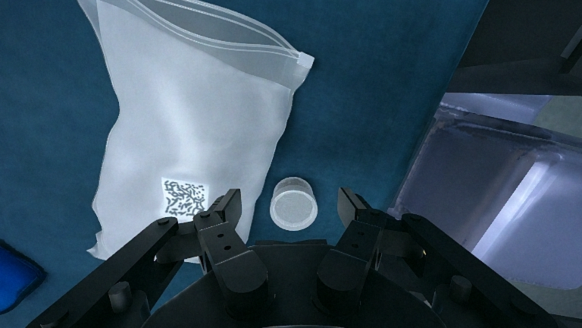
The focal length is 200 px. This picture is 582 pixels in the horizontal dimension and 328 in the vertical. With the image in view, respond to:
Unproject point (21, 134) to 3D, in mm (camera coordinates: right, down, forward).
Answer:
(-309, -34, 229)

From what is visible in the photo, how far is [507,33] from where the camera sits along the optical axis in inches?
10.68

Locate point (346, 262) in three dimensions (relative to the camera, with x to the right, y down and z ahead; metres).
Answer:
(0.017, 0.030, 0.062)

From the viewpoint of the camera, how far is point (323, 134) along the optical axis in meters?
0.234

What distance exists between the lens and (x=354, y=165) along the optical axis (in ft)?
0.816

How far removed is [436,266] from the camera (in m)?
0.078

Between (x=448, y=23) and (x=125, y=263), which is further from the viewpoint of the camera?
(x=448, y=23)

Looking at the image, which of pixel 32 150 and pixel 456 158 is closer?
pixel 32 150

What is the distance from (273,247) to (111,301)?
0.053 m

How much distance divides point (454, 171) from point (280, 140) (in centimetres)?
29.6

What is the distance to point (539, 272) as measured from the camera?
282 millimetres

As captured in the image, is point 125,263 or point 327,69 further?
point 327,69

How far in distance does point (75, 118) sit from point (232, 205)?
9.38 inches

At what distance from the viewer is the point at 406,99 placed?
222 millimetres

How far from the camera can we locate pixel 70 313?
54 millimetres

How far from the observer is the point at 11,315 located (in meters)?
0.335

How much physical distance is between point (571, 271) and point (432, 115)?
0.318 meters

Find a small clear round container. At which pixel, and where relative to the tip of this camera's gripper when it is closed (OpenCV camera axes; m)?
(283, 184), offset (-0.008, -0.003, 0.085)
